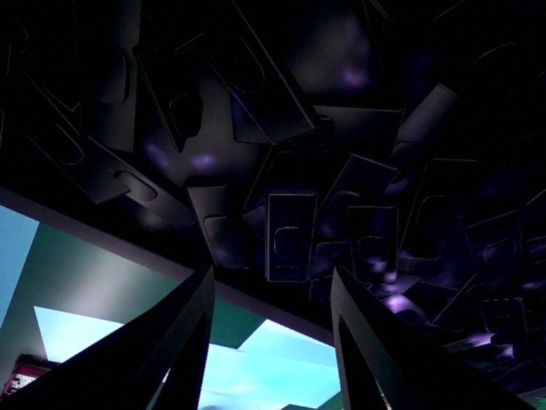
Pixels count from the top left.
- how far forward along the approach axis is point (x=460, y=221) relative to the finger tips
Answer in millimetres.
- roughly 17 mm
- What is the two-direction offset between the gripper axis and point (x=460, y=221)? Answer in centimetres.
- right by 6.6 cm, up by 1.2 cm
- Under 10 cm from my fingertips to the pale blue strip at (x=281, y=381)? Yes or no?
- no
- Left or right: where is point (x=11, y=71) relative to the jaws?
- left
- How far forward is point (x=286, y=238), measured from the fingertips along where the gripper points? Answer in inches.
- roughly 0.3 in
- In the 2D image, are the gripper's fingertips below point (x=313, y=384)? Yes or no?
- no
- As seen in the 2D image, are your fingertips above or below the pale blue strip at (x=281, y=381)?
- above
